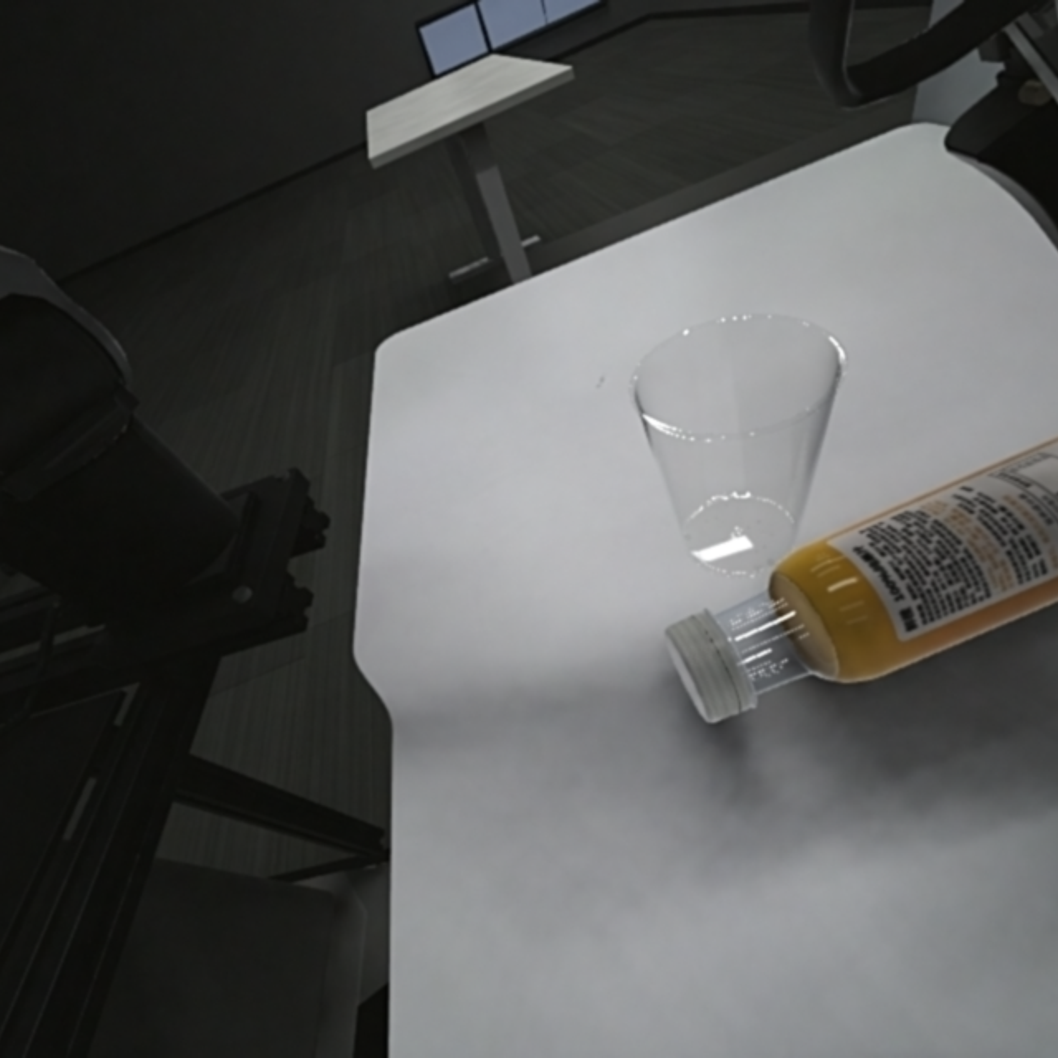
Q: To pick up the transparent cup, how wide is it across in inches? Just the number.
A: 3
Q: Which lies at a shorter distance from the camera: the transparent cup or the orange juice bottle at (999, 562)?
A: orange juice bottle
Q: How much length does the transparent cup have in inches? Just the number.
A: 4
